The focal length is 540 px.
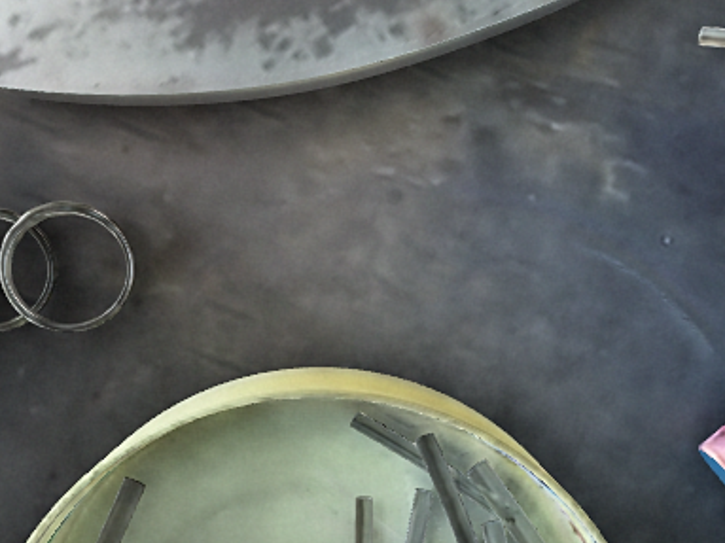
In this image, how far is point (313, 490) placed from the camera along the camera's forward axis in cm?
10.1

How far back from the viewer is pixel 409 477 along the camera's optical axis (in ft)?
0.332

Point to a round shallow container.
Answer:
(288,496)

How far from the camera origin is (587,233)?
0.329ft

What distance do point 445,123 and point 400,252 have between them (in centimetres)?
2.5

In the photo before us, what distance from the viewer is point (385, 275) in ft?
0.326

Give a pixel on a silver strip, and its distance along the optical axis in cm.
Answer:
(362, 536), 10.1 cm

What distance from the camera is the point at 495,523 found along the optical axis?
10.2 cm

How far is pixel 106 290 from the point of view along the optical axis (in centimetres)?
9.7

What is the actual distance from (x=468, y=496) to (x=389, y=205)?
53 millimetres

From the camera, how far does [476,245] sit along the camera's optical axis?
0.099 metres

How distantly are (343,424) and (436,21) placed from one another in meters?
0.070

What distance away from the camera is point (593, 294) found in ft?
0.333

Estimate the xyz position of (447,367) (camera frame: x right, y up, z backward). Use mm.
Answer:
(15, -17, -102)

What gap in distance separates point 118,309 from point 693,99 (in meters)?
0.109

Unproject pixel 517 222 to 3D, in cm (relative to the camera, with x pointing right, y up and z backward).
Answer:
(2.8, 0.9, -9.9)
